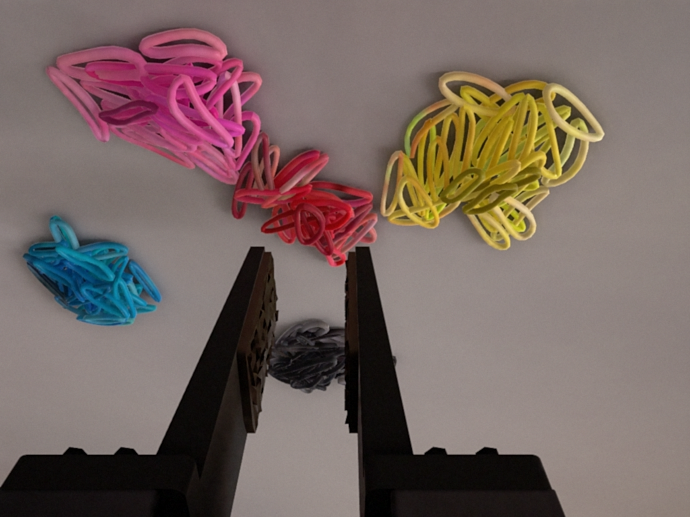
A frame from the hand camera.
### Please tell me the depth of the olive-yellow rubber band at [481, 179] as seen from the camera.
approx. 15.3 cm

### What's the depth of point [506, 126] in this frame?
approx. 14.8 cm

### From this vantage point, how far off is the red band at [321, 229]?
approx. 17.9 cm

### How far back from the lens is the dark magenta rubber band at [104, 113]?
approx. 15.8 cm

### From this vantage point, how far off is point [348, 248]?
approx. 19.5 cm

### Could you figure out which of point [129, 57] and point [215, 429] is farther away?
point [129, 57]

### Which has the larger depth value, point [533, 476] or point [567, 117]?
point [567, 117]

